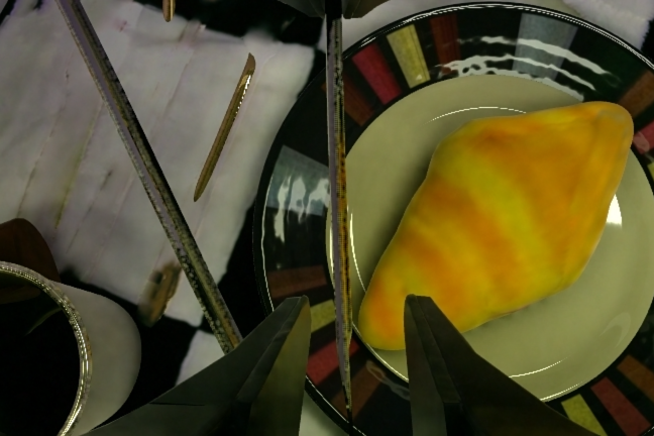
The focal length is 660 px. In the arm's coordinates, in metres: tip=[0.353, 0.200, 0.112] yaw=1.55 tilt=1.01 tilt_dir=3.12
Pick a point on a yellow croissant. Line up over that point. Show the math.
Yellow croissant: pixel (539, 189)
Where the gripper would land: (360, 303)
Error right in the picture ≈ 0.073 m
Error up in the picture ≈ 0.047 m
Picture right, in the arm's axes = (cos(yaw), sin(yaw)) = (cos(1.55), sin(1.55)) = (0.021, 1.000)
Picture up, in the arm's axes = (-sin(yaw), cos(yaw)) = (-1.000, 0.021)
Move = error right × picture right + error up × picture up = 0.073 × (0.021, 1.000) + 0.047 × (-1.000, 0.021) = (-0.045, 0.074) m
Target = tip + move = (0.353, 0.200) + (-0.045, 0.074) = (0.308, 0.274) m
Distance to move = √((-0.045)² + 0.074²) = 0.087 m
Already lined up (within 0.02 m)? 0.087 ≥ 0.02, so no
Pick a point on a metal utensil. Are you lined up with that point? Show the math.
Metal utensil: pixel (221, 135)
Where the gripper would land: (360, 303)
Error right in the picture ≈ -0.070 m
Error up in the picture ≈ 0.083 m
Picture right, in the arm's axes = (cos(yaw), sin(yaw)) = (cos(1.55), sin(1.55)) = (0.021, 1.000)
Picture up, in the arm's axes = (-sin(yaw), cos(yaw)) = (-1.000, 0.021)
Move = error right × picture right + error up × picture up = -0.070 × (0.021, 1.000) + 0.083 × (-1.000, 0.021) = (-0.084, -0.068) m
Target = tip + move = (0.353, 0.200) + (-0.084, -0.068) = (0.269, 0.132) m
Distance to move = √((-0.084)² + (-0.068)²) = 0.108 m
Lined up (within 0.02 m)? 0.108 ≥ 0.02, so no
